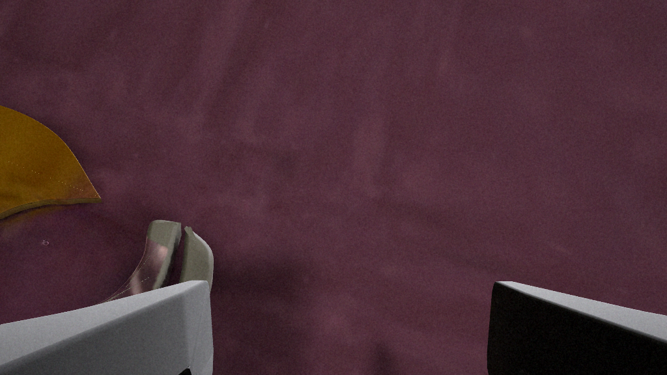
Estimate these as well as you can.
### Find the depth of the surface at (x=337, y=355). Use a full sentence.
Relative to the camera, the surface at (x=337, y=355) sits at a depth of 207mm.

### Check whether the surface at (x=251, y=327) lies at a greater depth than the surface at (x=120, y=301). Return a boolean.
True

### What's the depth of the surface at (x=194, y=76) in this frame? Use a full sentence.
Measured from the camera, the surface at (x=194, y=76) is 242mm away.

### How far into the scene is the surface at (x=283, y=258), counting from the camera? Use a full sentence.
In this image, the depth of the surface at (x=283, y=258) is roughly 218mm.

